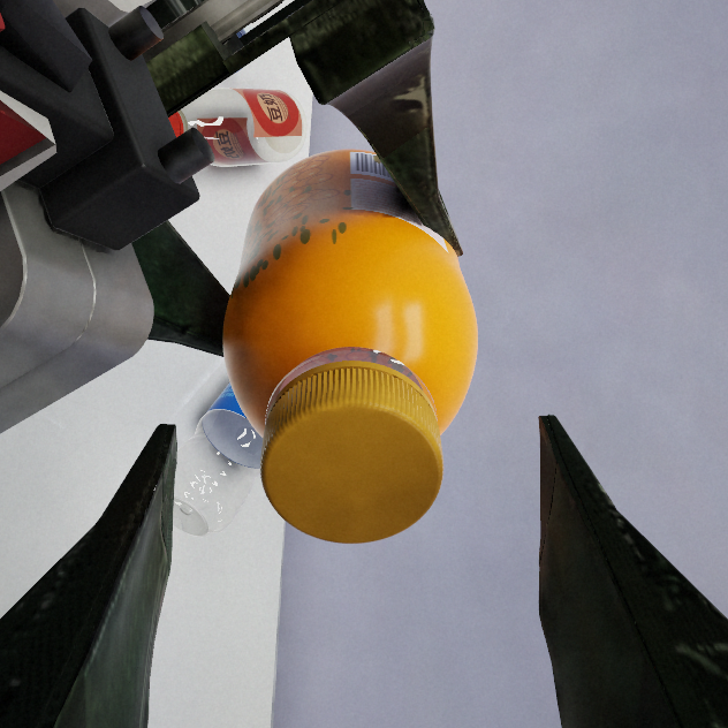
How far into the scene is point <334, 558>, counting from the camera?
A: 35 centimeters
B: 49 centimeters
C: 69 centimeters
D: 97 centimeters
-> C
Camera distance of point <470, 357>?
A: 7 centimeters
B: 4 centimeters
C: 12 centimeters
D: 19 centimeters
-> D
Point <651, 252> — depth?
A: 28 centimeters
B: 14 centimeters
C: 7 centimeters
D: 58 centimeters
-> D
